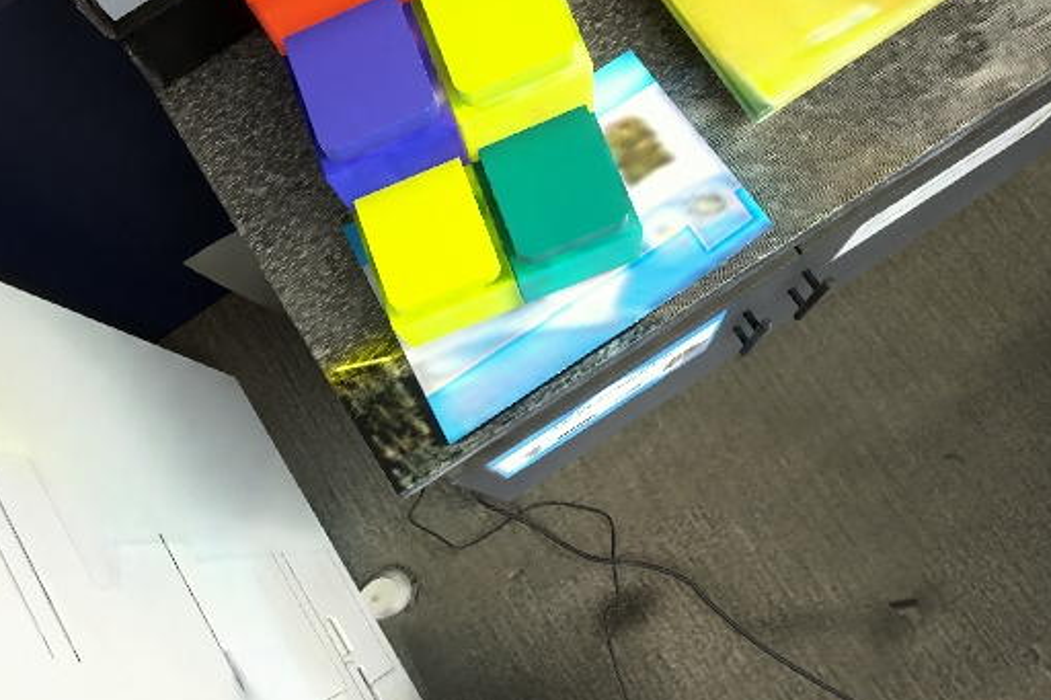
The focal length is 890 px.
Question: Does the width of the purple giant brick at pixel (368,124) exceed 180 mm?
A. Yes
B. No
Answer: B. No

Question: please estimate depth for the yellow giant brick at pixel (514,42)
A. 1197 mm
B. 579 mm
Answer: B. 579 mm

